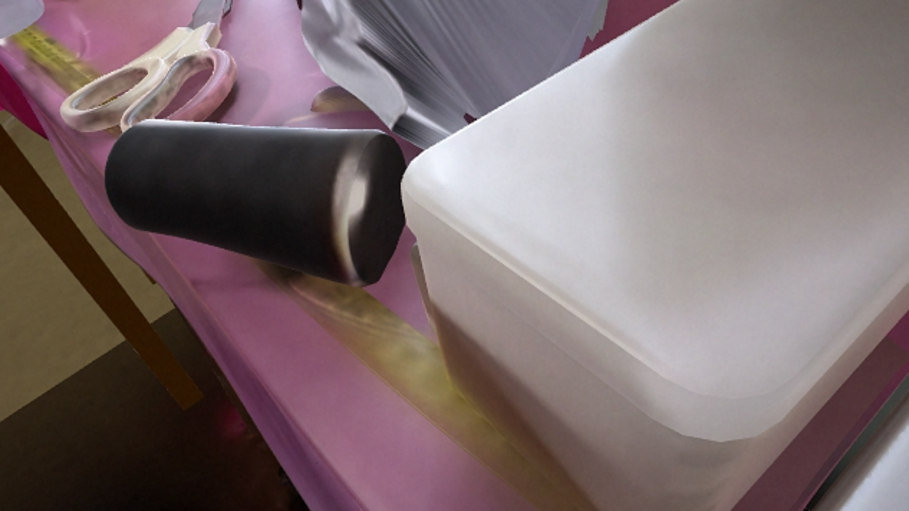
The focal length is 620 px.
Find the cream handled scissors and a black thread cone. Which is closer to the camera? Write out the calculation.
Cream handled scissors: at (154, 86), depth ≈ 30.3 cm
Black thread cone: at (353, 233), depth ≈ 17.7 cm
Compare the depths: 17.7 < 30.3
Closer: black thread cone
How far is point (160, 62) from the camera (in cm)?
31.6
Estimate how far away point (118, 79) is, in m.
0.321
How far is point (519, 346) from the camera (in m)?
0.119
